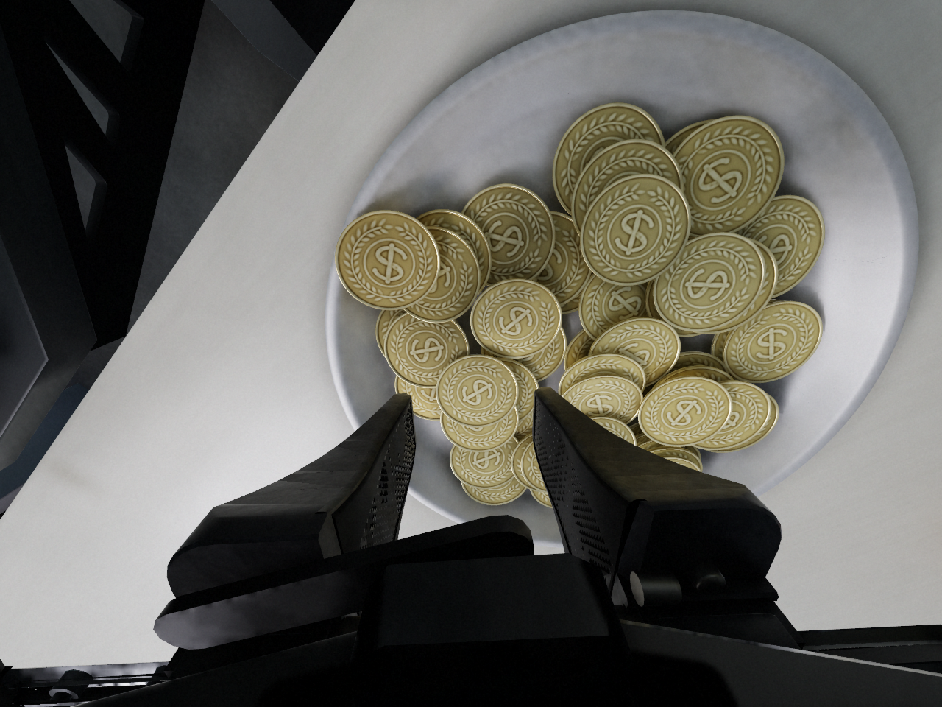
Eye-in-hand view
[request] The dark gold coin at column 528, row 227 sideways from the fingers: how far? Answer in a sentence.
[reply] The TCP must translate sideways to align with the dark gold coin at column 528, row 227, by 0.7 inches right.
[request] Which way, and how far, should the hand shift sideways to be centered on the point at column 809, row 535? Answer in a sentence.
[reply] The lateral move that lines the hand up with the point at column 809, row 535 is 7.1 inches right.
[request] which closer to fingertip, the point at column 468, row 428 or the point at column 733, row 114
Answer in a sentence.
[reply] The jaws are nearer to one of the point at column 468, row 428 and the point at column 733, row 114, namely the point at column 468, row 428.
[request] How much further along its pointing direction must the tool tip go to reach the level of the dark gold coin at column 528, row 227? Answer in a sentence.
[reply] The forward distance from the fingertips along the gripper's pointing direction to the dark gold coin at column 528, row 227 is 0.7 inches.
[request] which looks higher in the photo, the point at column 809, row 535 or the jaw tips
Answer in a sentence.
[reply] In the photo, the jaw tips appear higher than the point at column 809, row 535.
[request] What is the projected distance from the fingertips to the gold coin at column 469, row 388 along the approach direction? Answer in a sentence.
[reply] To be level with the gold coin at column 469, row 388, the gripper must still advance 0.8 inches.
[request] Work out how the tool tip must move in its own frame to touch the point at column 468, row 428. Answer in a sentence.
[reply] In the end effector's own frame, reaching the point at column 468, row 428 takes a move of 0.1 inches left, 0.9 inches down and 0.9 inches forward.
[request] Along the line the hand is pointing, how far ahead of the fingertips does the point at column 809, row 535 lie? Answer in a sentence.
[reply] The axial distance from the jaws to the point at column 809, row 535 is 0.9 inches.
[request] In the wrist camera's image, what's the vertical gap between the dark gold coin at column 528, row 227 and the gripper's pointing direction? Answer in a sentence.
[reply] To line the gripper up with the dark gold coin at column 528, row 227 in its own frame, it must move 2.4 inches up.
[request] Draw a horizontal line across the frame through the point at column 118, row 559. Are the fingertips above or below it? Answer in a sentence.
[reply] The fingertips appear above the point at column 118, row 559 in the frame.
